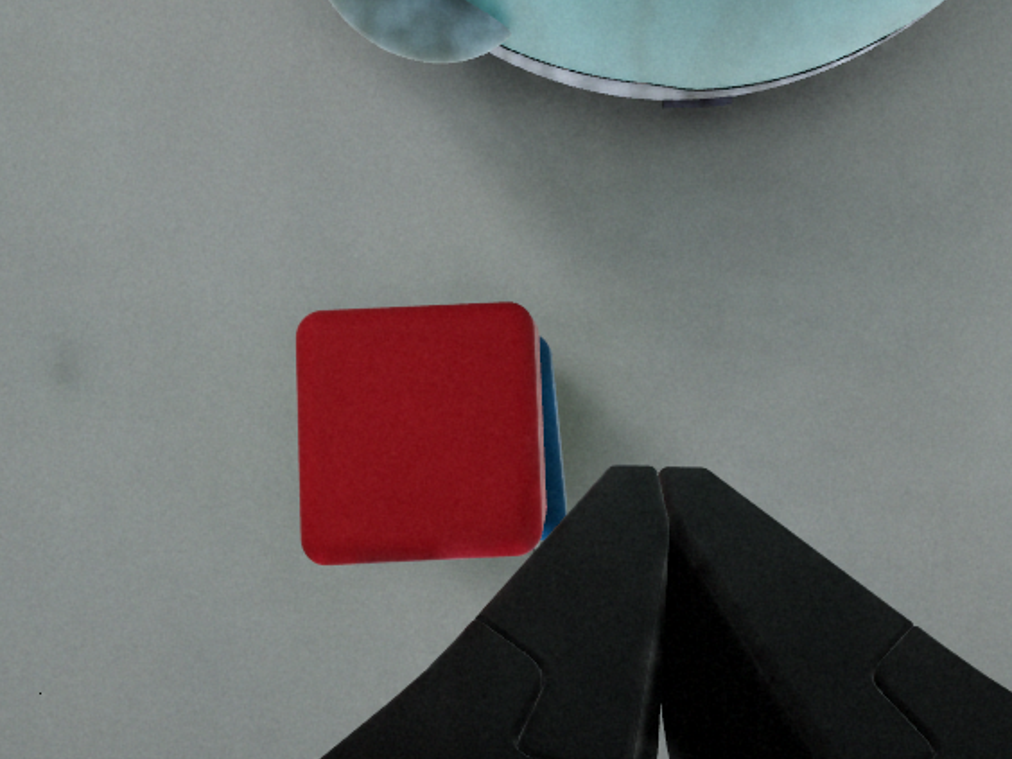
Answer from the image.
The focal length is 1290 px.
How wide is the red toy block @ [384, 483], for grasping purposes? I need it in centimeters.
around 2.5 centimeters
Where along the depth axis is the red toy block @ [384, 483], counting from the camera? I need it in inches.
around 5.2 inches
